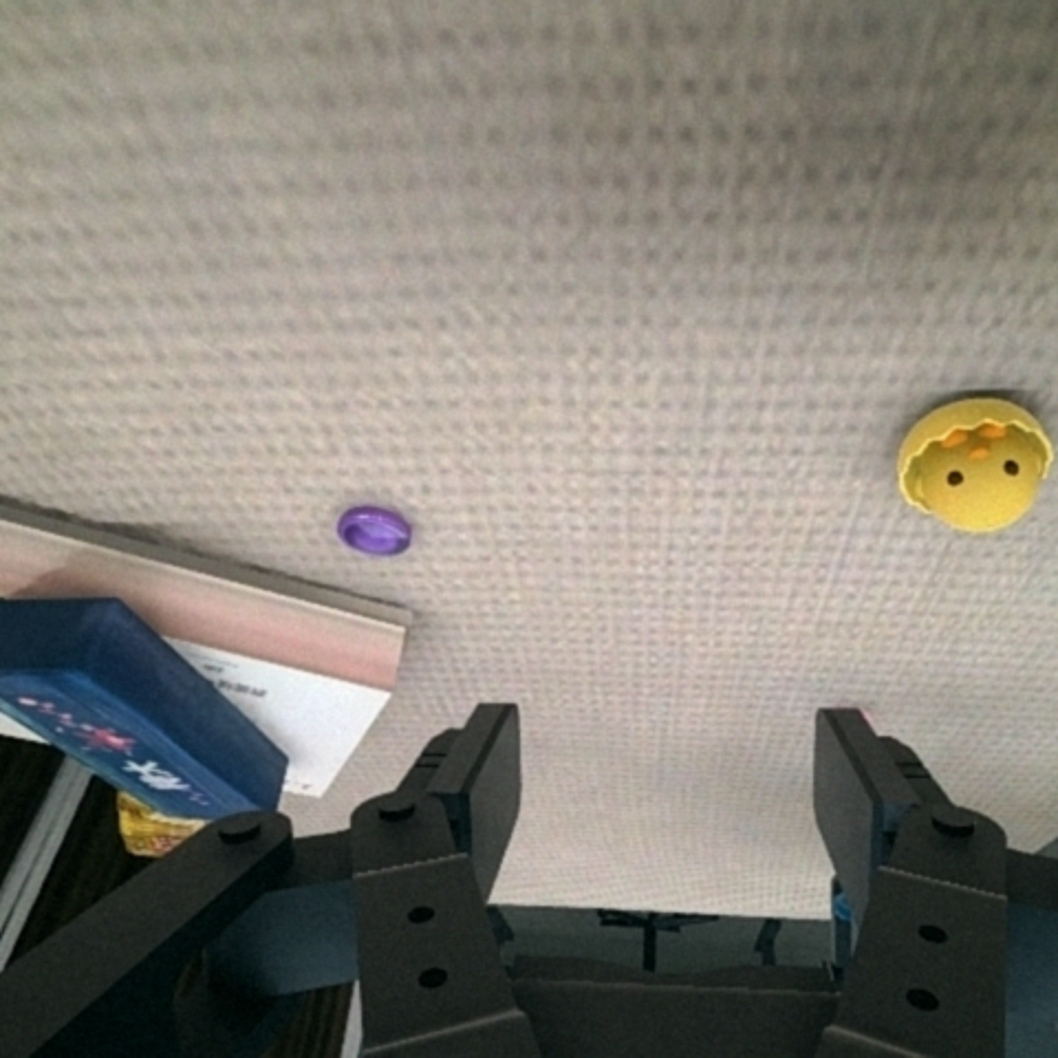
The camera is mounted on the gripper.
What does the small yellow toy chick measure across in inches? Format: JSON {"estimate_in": 1.4}
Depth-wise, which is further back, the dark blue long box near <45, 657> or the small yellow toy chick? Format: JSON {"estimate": "dark blue long box"}
